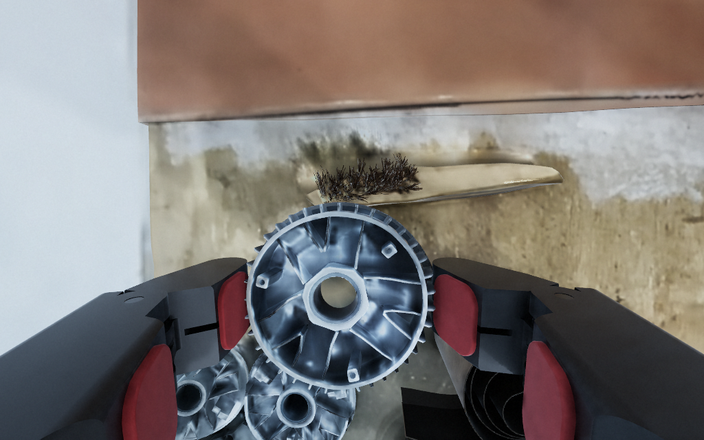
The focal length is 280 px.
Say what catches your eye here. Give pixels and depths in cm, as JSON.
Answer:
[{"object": "wooden brush", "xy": [401, 179], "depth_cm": 23.0}]

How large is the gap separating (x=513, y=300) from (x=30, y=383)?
0.487 ft

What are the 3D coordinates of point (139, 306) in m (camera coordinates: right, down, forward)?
(-0.076, 0.031, 0.099)

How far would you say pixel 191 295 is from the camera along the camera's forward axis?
0.120m

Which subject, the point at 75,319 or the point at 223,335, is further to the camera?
the point at 223,335

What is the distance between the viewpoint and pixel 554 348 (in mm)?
76

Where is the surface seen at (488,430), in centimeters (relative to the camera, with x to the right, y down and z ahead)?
(9.2, 14.2, 18.7)

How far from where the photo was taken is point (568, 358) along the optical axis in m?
0.070

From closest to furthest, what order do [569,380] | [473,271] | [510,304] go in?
1. [569,380]
2. [510,304]
3. [473,271]

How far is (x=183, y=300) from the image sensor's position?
11.8cm

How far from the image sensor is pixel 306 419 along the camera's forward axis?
9.89 inches

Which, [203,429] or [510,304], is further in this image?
[203,429]

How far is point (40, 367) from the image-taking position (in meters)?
0.067

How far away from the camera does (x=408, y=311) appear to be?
0.147 metres

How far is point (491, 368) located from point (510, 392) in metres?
0.083

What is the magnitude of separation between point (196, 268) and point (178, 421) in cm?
23.7

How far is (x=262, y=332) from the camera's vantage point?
152 mm

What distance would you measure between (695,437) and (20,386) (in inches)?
5.19
